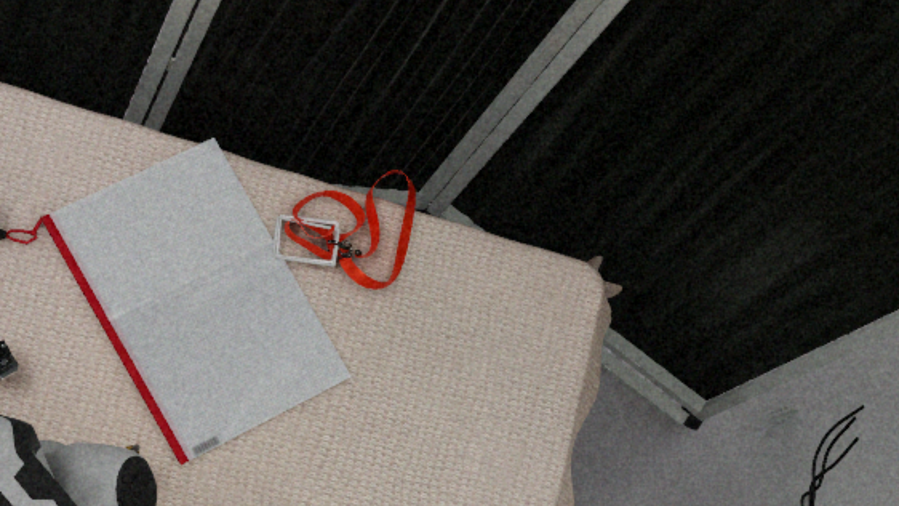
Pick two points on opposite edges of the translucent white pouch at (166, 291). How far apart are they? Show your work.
Real span ≈ 32.1 cm
Edges: (106, 187), (246, 430)
Span in the image = √((246 - 106)² + (430 - 187)²) = 280 px
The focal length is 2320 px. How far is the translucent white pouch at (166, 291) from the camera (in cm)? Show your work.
Depth = focal length · real span / span in the image = 2320 · 32.1 / 280 = 266.0 cm
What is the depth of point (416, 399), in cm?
271.1
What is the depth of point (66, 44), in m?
2.93
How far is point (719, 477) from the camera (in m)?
3.60
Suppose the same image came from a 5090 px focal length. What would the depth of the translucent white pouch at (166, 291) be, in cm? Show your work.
Depth = focal length · real span / span in the image = 5090 · 32.1 / 280 = 583.5 cm
